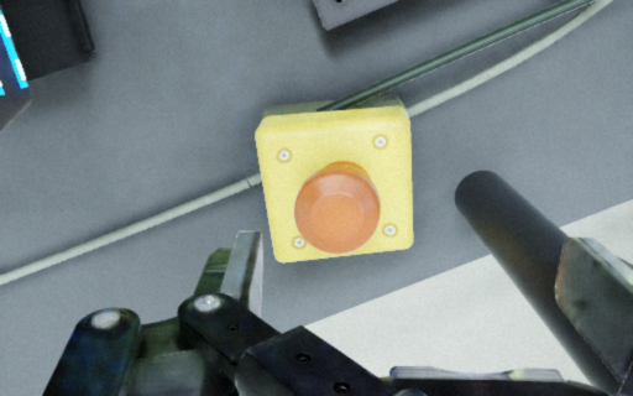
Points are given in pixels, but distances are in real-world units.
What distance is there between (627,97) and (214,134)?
0.771ft

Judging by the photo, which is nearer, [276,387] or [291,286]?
[276,387]

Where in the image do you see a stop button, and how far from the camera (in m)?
(324,203), 0.228 m

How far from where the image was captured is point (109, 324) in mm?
102

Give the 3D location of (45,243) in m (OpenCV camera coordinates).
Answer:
(-0.163, 0.027, 0.327)

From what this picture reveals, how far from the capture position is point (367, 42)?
0.294m

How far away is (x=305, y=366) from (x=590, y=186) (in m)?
0.295

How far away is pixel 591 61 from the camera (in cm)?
30.2

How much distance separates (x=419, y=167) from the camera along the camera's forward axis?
1.048ft

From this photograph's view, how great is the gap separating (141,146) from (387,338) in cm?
109.9

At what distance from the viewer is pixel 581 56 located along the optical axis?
0.301 metres

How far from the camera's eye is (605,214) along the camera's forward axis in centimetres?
121.7

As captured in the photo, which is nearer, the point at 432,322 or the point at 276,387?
the point at 276,387

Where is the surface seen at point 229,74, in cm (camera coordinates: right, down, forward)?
(-4.7, -6.7, 29.7)

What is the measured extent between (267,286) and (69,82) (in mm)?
164

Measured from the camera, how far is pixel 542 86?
0.305 metres

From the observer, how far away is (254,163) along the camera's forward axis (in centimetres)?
31.5

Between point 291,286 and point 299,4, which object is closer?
point 299,4
